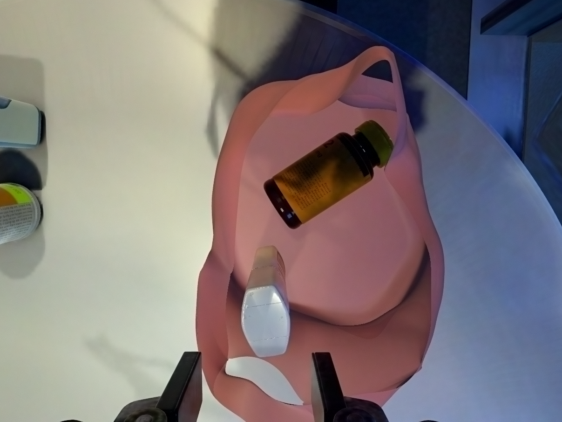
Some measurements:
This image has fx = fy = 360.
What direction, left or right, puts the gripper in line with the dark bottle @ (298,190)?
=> right
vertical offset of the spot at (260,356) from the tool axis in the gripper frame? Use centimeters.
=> 3.5 centimeters down
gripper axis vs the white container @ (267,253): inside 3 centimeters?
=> yes
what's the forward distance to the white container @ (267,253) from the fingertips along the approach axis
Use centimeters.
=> 16.2 centimeters
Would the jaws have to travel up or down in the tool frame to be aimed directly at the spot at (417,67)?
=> up
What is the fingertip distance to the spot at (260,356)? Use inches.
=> 3.5 inches
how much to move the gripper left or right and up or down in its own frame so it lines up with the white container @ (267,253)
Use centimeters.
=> 0.4 centimeters right, 1.2 centimeters up
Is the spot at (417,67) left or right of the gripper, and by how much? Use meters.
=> 0.139 meters right
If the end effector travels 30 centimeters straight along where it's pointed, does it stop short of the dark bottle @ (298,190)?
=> no
